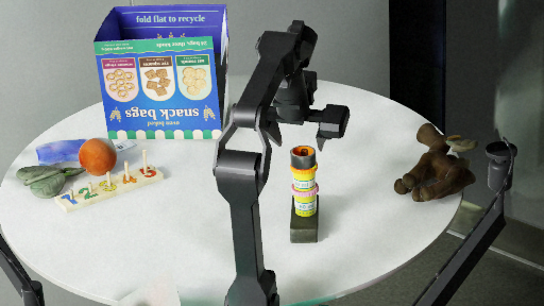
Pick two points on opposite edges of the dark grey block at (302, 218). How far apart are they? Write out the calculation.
True size ≈ 5.2 cm
Edges: (290, 218), (318, 218)
Apparent size = 318 - 290 = 28 px
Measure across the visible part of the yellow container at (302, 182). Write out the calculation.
True size ≈ 4.1 cm
Edges: (293, 181), (315, 181)
Apparent size = 315 - 293 = 22 px
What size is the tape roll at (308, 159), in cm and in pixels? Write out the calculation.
True size ≈ 4.7 cm
Edges: (290, 157), (316, 157)
Apparent size = 316 - 290 = 26 px
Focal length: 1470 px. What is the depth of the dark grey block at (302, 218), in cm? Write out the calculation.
Distance from the camera = focal length × true size / apparent size = 1470 × 5.2 / 28 = 273.0 cm
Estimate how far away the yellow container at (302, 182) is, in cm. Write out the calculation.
Distance from the camera = focal length × true size / apparent size = 1470 × 4.1 / 22 = 274.0 cm
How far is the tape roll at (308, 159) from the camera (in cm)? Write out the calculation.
Distance from the camera = focal length × true size / apparent size = 1470 × 4.7 / 26 = 265.7 cm
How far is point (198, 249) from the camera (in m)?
2.67
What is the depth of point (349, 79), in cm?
427.6
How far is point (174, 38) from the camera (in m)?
2.94
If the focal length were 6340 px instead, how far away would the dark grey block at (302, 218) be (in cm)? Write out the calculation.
Distance from the camera = focal length × true size / apparent size = 6340 × 5.2 / 28 = 1177.4 cm
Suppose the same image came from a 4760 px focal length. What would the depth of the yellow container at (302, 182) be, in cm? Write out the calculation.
Distance from the camera = focal length × true size / apparent size = 4760 × 4.1 / 22 = 887.1 cm
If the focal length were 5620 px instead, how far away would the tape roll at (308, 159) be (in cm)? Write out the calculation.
Distance from the camera = focal length × true size / apparent size = 5620 × 4.7 / 26 = 1015.9 cm
